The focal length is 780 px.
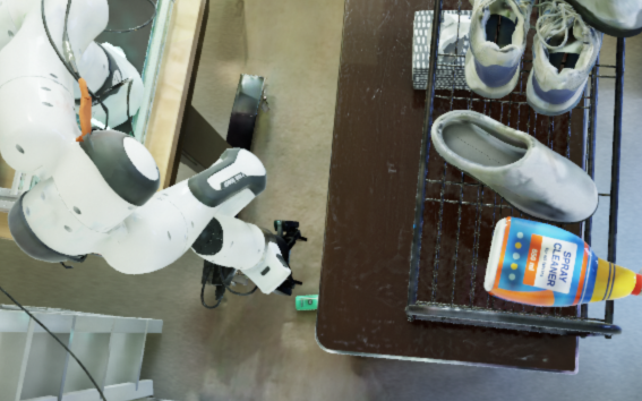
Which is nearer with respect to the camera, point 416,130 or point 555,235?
point 555,235

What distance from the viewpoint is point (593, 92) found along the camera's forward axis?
1.359m

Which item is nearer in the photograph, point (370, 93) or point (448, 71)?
point (448, 71)

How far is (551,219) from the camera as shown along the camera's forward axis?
3.693 ft

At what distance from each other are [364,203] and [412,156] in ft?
0.432

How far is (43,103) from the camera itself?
3.386 ft

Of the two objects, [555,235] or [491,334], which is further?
[491,334]

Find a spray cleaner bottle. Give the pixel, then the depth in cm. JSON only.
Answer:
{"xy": [555, 273], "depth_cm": 108.8}

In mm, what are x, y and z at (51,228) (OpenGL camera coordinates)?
(-354, -36, -1036)

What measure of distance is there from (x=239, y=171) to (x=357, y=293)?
1.109 feet

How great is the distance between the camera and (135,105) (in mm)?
1521

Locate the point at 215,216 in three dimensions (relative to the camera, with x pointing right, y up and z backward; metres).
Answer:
(-0.181, -0.028, -1.347)

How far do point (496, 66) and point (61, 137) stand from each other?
0.611 meters

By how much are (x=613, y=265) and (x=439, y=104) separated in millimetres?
548

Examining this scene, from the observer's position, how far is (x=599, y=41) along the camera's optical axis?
112.9 cm

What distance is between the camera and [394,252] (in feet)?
4.917

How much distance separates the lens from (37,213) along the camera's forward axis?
103.5 centimetres

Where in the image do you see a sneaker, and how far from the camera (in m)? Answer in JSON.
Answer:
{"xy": [581, 54], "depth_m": 1.130}

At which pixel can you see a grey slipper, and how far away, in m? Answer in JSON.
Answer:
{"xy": [528, 161], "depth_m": 1.094}

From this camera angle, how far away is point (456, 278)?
1.476 meters
